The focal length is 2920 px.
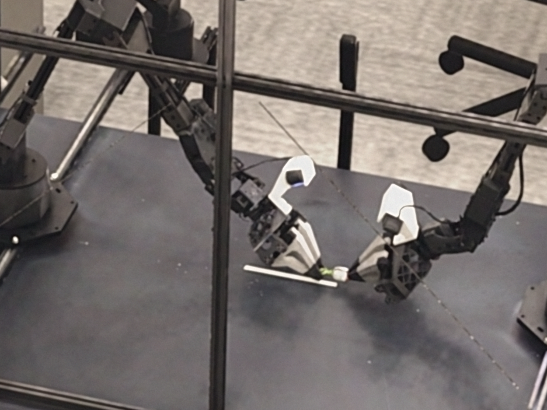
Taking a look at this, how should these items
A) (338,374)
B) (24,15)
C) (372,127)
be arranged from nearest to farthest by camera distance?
(338,374) → (24,15) → (372,127)

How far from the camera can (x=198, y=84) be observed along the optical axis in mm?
6408

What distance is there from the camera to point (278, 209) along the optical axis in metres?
4.466

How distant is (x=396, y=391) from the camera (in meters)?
4.293

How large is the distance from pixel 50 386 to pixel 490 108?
2118 millimetres

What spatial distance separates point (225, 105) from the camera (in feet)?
12.665

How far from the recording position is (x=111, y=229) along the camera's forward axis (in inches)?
181.65

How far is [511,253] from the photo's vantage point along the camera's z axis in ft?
15.110

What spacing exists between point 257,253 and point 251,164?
383 millimetres

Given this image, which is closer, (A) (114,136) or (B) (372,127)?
(A) (114,136)

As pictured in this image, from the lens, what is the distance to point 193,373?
4.309 metres

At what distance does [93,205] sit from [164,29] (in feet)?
1.461

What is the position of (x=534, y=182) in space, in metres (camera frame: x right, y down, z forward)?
(0.550, -0.048, 6.139)

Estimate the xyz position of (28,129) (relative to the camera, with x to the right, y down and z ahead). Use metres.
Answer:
(-0.406, -0.125, 4.848)

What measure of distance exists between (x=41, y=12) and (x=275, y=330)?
1.778m

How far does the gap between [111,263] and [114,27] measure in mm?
411

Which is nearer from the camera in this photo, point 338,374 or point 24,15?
point 338,374

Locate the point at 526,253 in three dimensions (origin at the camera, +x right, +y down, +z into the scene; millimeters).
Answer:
(401, 78, 4606)

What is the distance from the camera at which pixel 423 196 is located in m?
4.731

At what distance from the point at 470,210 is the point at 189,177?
0.620 m

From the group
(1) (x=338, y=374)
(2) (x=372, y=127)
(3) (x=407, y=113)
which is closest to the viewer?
(3) (x=407, y=113)

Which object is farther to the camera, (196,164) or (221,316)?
(196,164)

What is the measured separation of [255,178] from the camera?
4479 mm
